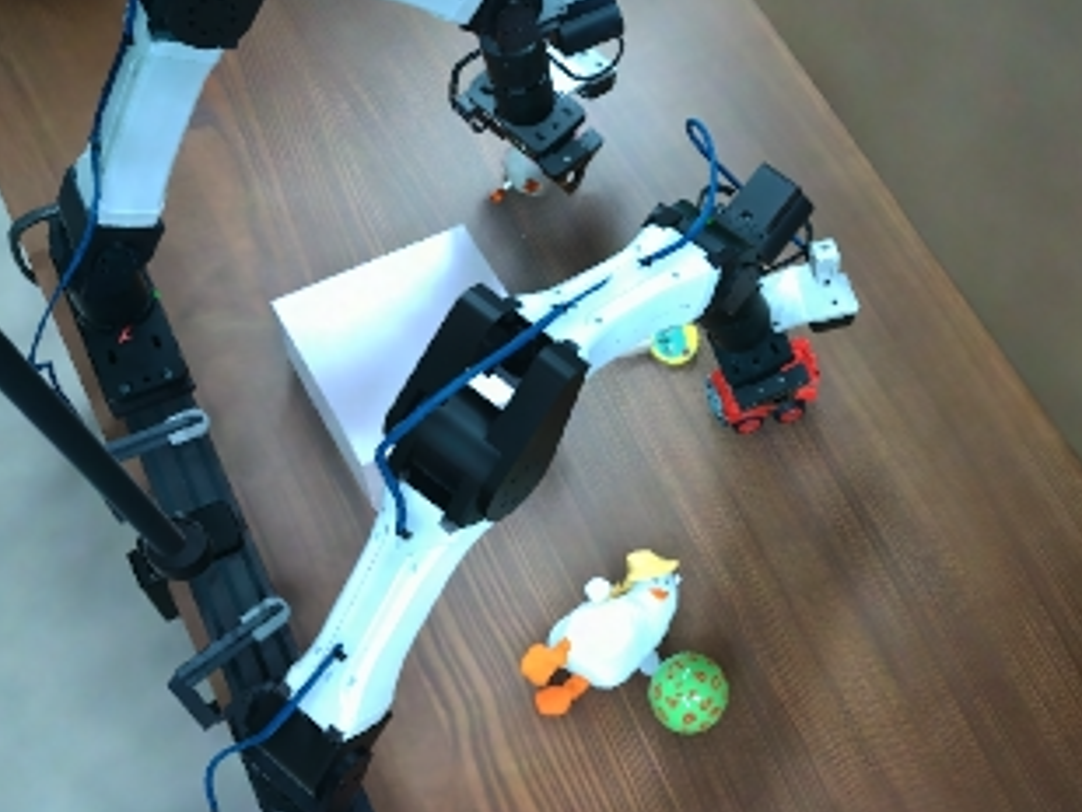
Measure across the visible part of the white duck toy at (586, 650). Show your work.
Real size ≈ 14.3 cm
Edges: (536, 684), (675, 592)
Size in pixels = sqrt((675 - 536)^2 + (684 - 592)^2) = 167 px
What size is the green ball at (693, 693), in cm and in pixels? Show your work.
Real size ≈ 6.5 cm
Edges: (648, 693), (727, 693)
Size in pixels = 727 - 648 = 79 px
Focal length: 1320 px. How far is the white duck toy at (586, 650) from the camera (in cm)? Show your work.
Depth = focal length * real size / size in pixels = 1320 * 14.3 / 167 = 113.0 cm
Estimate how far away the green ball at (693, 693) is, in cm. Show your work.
Depth = focal length * real size / size in pixels = 1320 * 6.5 / 79 = 108.6 cm
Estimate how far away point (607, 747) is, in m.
1.115
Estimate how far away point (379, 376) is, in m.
1.149
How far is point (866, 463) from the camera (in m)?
1.271
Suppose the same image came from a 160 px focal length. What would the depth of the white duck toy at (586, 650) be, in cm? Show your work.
Depth = focal length * real size / size in pixels = 160 * 14.3 / 167 = 13.7 cm
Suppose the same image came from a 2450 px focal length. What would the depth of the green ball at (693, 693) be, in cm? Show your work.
Depth = focal length * real size / size in pixels = 2450 * 6.5 / 79 = 201.6 cm
